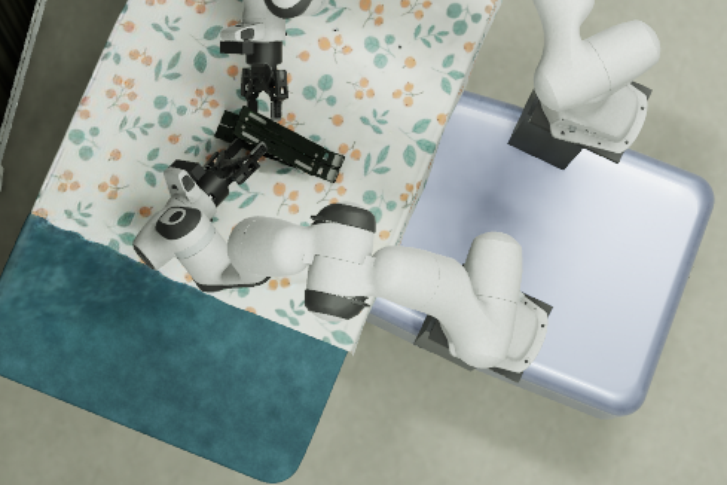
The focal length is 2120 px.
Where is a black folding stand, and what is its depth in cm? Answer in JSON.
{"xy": [280, 136], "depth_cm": 435.7}
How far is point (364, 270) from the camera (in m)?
3.839
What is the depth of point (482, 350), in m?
3.946
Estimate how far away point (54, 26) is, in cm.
524.2
